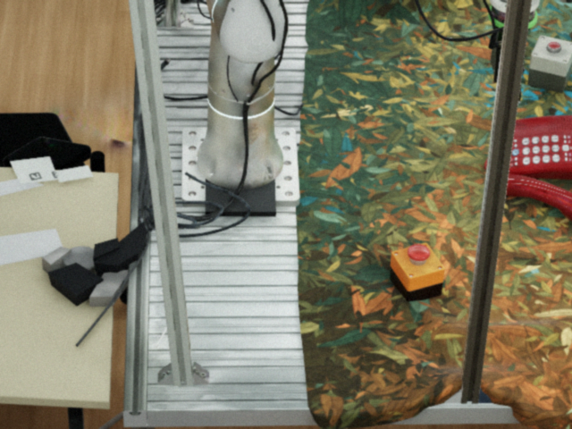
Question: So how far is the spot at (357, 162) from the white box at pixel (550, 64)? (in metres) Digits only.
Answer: 0.46

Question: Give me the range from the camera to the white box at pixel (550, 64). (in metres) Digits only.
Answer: 3.88

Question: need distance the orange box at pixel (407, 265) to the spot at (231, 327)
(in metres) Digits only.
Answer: 0.33

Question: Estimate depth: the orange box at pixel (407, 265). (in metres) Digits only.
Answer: 3.42

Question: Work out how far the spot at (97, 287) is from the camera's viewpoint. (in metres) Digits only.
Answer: 3.45

